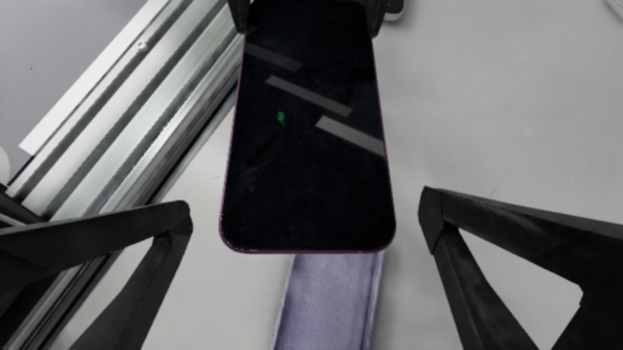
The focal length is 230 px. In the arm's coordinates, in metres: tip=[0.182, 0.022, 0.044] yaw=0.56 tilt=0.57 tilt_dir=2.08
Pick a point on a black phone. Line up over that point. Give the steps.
Black phone: pixel (285, 91)
Going straight down, the gripper lands at: (307, 214)
Error right in the image ~ -0.011 m
Error up in the image ~ 0.060 m
Image right, in the arm's axes = (cos(yaw), sin(yaw)) = (cos(0.56), sin(0.56)) = (0.847, 0.531)
Image up, in the arm's axes = (-sin(yaw), cos(yaw)) = (-0.531, 0.847)
Move = error right * image right + error up * image up = -0.011 * (0.847, 0.531) + 0.060 * (-0.531, 0.847) = (-0.041, 0.045) m
New position = tip + move = (0.182, 0.022) + (-0.041, 0.045) = (0.141, 0.067) m
Distance to move = sqrt((-0.041)**2 + 0.045**2) = 0.061 m
Already lined up (within 0.02 m)? 0.061 >= 0.02, so no
